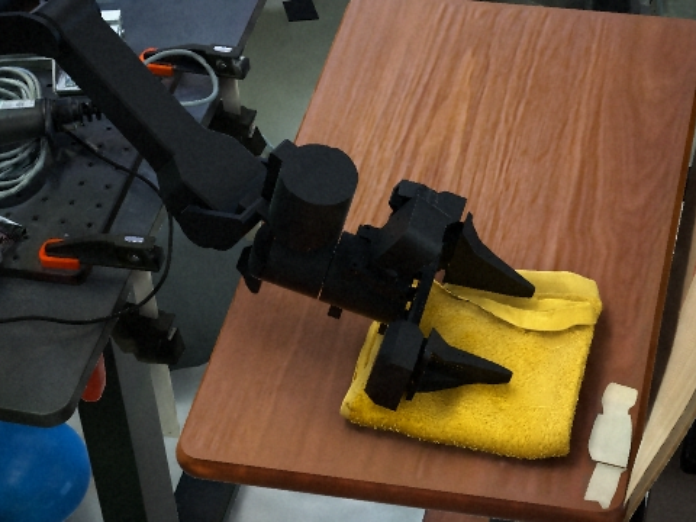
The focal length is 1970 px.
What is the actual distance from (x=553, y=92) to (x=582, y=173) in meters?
0.11

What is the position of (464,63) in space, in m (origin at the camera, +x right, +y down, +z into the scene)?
(0.107, -0.181, 1.799)

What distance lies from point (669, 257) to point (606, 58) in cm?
26.2

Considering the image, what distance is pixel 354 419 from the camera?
1477 millimetres

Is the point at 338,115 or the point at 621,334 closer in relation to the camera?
the point at 621,334

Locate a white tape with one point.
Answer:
(614, 432)

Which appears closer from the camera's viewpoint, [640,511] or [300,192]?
[300,192]

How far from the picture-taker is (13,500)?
2303 mm

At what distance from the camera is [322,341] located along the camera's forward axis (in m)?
1.56

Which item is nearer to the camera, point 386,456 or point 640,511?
point 386,456

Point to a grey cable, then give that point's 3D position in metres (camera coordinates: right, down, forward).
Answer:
(35,147), at (-0.280, -0.102, 1.770)

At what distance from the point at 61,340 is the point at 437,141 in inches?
14.48

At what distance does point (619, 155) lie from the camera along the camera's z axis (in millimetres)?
1691

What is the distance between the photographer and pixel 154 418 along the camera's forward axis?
2072 mm

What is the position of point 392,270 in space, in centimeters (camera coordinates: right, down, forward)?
(3.3, 0.7, 145.8)

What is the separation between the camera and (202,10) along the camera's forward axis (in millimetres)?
1951

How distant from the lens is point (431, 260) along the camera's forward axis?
1.44m

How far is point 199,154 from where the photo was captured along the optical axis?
150.0 centimetres

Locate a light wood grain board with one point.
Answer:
[666,402]

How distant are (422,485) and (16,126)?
0.55 metres
